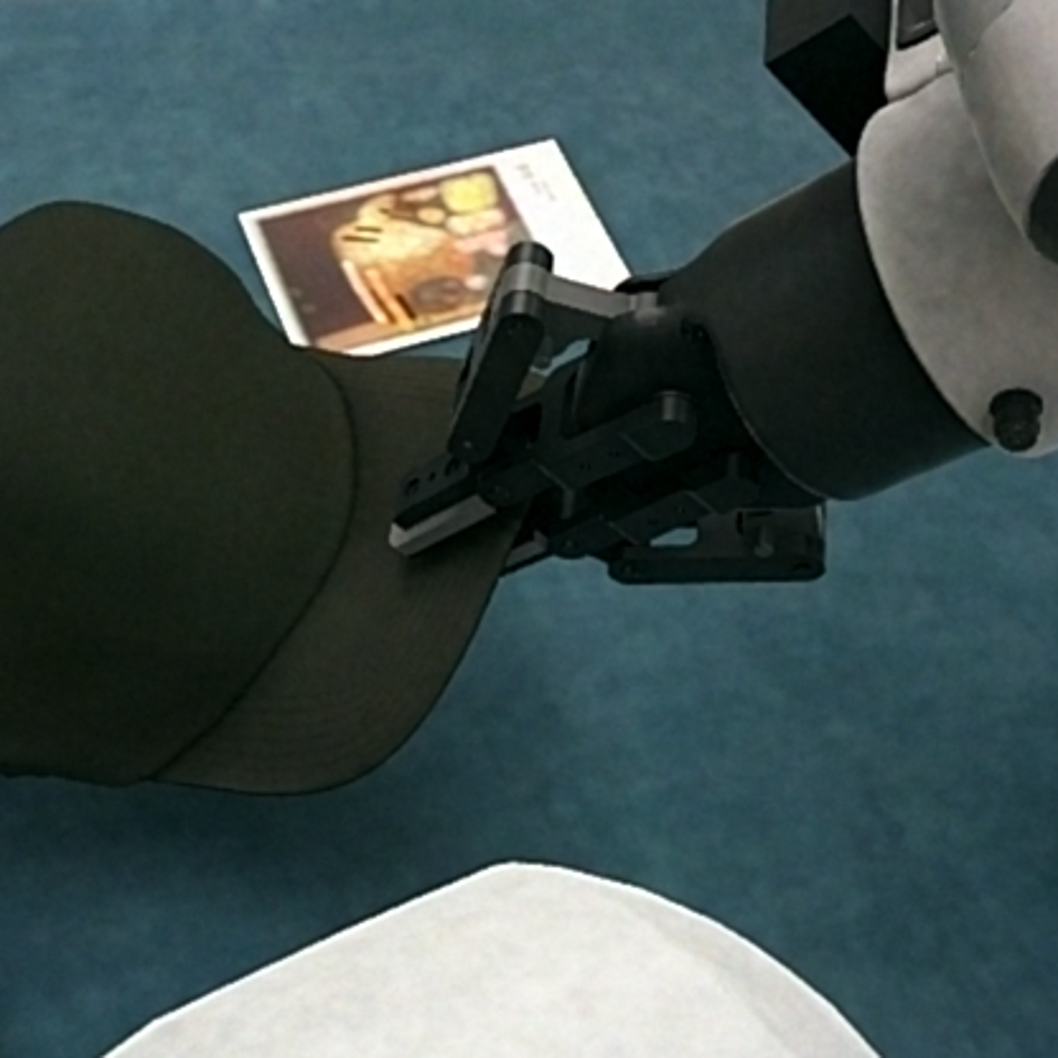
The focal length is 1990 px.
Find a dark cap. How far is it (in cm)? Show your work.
Position in the image: (235, 558)
Edge pixels: (34, 775), (253, 300)
Apparent size = sqrt((253 - 34)^2 + (775 - 300)^2) = 523 px
Real size ≈ 15.8 cm
Depth = focal length * real size / apparent size = 1990 * 15.8 / 523 = 60.1 cm
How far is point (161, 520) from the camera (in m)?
0.556
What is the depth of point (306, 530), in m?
0.584
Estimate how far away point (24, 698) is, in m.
0.574
